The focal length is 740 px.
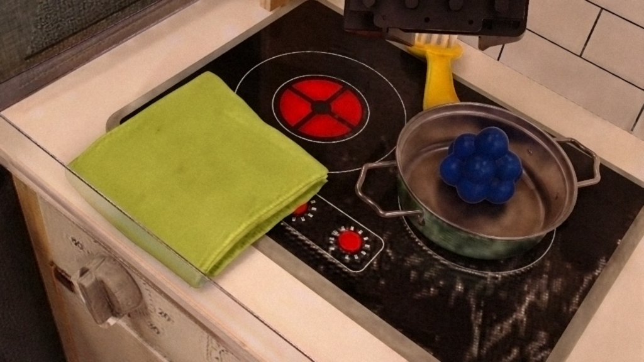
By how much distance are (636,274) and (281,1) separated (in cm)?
29.4

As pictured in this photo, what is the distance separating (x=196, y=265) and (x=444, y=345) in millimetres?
126

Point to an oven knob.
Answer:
(105, 281)

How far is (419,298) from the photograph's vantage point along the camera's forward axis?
372 mm

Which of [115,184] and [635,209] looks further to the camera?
[635,209]

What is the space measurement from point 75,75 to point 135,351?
0.598 ft

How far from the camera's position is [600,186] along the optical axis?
0.438 metres

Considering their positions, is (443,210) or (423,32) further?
(443,210)

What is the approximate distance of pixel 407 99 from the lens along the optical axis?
0.469 metres

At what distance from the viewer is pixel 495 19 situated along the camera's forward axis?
13.41 inches

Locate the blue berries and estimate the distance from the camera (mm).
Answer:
[488, 153], 399 mm

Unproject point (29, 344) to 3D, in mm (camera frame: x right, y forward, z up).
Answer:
(-293, 740, -164)

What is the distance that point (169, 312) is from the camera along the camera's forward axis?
41.6 centimetres

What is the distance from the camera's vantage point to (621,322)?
382 mm

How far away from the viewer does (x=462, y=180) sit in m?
0.406

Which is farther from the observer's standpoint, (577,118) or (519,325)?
(577,118)

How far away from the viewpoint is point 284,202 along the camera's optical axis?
1.287ft

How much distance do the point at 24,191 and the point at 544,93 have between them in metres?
0.342

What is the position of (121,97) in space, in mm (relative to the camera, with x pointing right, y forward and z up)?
(-121, 447, 50)
